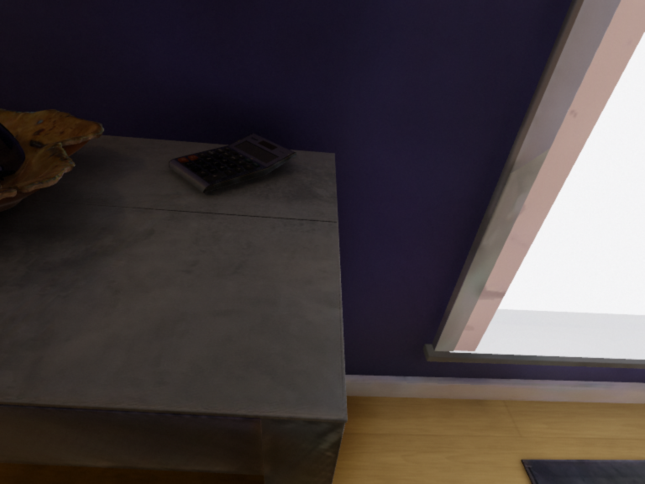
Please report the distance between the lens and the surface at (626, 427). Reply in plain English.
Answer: The surface at (626, 427) sits about 1003 millimeters away.
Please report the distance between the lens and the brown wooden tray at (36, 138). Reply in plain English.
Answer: The brown wooden tray at (36, 138) sits about 426 millimeters away.
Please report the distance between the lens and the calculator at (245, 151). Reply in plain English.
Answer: The calculator at (245, 151) sits about 491 millimeters away.
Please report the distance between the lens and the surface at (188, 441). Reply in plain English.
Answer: The surface at (188, 441) sits about 216 millimeters away.
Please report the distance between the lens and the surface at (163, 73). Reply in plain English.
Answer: The surface at (163, 73) sits about 526 millimeters away.
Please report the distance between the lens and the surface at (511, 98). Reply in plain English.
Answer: The surface at (511, 98) sits about 556 millimeters away.
